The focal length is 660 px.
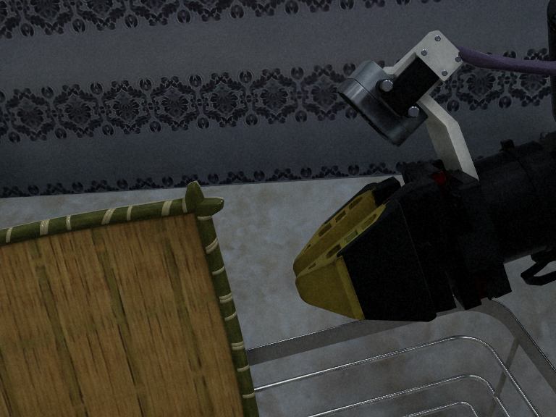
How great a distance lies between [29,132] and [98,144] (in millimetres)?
86

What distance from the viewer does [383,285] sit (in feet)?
1.06

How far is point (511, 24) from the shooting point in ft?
2.37

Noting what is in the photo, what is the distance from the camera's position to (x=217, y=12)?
728 millimetres

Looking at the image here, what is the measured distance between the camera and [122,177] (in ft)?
2.82

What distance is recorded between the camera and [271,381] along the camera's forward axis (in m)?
0.53

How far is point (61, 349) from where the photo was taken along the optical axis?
37.1 centimetres

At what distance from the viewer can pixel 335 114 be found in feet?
2.61

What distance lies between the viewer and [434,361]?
0.53 m

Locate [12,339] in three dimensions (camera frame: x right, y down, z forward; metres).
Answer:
(-0.146, 0.072, 0.364)

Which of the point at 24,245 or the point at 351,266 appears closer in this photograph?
the point at 351,266

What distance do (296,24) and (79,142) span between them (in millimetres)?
310

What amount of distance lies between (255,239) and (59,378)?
0.33m

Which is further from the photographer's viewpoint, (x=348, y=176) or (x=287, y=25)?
(x=348, y=176)

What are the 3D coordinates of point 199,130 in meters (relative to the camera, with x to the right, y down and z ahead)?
(-0.097, -0.096, 0.815)

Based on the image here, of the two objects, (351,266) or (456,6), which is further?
(456,6)

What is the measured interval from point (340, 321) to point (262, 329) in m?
0.07
